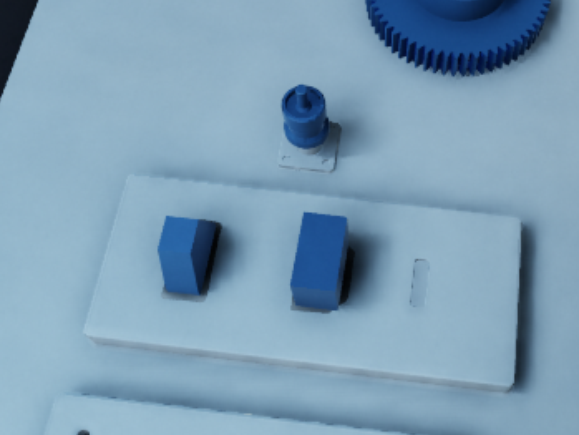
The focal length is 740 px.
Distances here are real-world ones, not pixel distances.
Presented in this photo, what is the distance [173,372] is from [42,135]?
0.090m

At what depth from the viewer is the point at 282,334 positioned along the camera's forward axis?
0.202m

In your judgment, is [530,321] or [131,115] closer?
[530,321]

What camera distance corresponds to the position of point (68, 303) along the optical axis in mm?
222

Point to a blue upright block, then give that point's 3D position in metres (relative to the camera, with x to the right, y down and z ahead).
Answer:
[188,258], at (-0.026, 0.011, 0.197)

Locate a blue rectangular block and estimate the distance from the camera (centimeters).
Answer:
(312, 249), 19.4 centimeters

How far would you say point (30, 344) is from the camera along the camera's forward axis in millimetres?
218

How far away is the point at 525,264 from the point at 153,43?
14.2 centimetres

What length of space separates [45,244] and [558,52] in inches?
6.85

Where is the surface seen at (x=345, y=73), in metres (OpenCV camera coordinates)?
(0.019, -0.047, 0.246)

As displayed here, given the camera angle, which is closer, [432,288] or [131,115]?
[432,288]

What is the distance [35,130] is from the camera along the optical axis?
0.247m

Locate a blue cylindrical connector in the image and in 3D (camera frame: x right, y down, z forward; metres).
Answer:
[301,123], at (0.004, -0.026, 0.212)

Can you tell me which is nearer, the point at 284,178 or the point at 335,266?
the point at 335,266

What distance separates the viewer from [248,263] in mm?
212

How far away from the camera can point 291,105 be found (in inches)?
8.49

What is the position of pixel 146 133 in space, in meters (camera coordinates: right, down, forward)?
(-0.044, -0.026, 0.243)

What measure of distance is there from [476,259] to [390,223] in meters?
0.027

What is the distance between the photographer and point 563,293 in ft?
0.682

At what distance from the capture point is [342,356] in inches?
7.80
